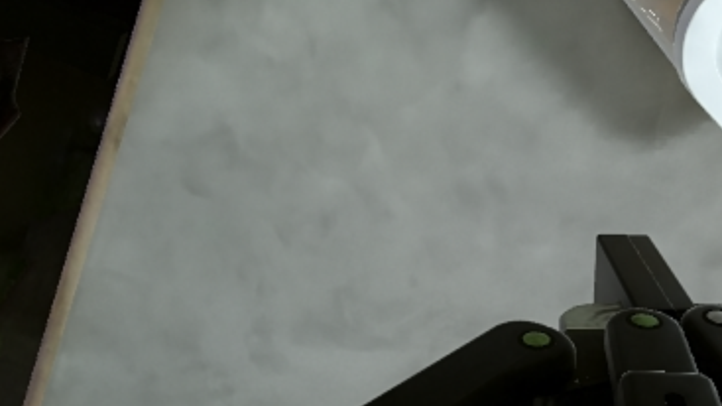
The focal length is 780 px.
Q: distance camera point (624, 241)
I need it in centimeters. A rough figure will do. Return JSON.
A: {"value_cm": 16}
Q: Can you tell how far point (396, 229) is from the camera in centimeters? A rough figure will do. Return JSON.
A: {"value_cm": 45}
Q: At what distance from the camera does point (492, 235) appear in centimeters? A rough figure will do. Return JSON.
A: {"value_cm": 44}
Q: is point (75, 50) further away than 50 cm from cam
Return JSON.
A: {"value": true}
